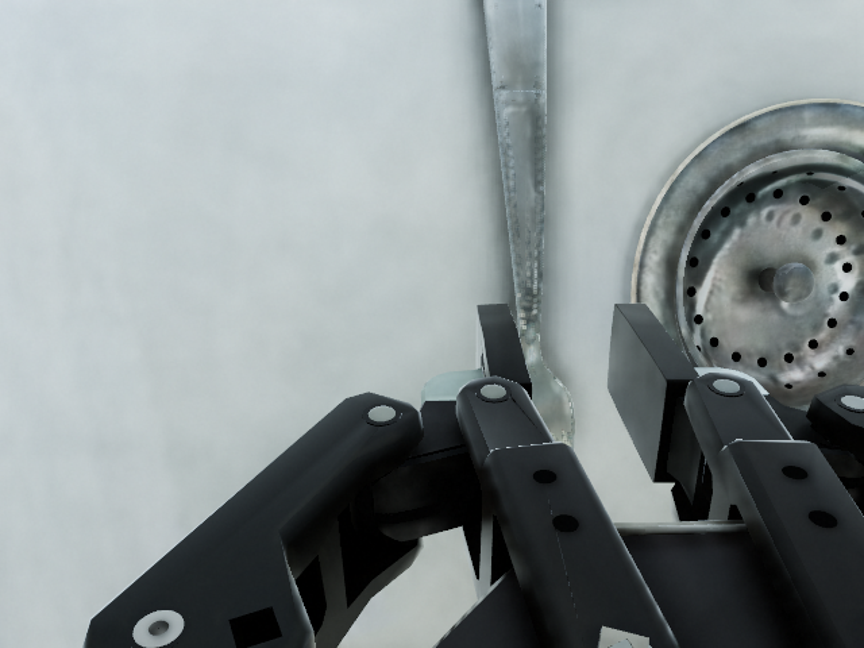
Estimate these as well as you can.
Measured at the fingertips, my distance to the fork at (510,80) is 8.4 centimeters.
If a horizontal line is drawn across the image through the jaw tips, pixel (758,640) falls below it.
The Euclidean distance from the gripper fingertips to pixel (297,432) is 8.7 centimeters.
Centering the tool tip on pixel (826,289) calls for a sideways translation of 10.3 centimeters to the right.
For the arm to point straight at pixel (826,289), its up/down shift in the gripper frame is 1.9 centimeters down.
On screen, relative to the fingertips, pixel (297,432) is lower.
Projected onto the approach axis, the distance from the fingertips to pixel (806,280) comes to 6.1 centimeters.
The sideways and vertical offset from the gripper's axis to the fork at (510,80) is 0.4 centimeters to the left and 4.8 centimeters up.
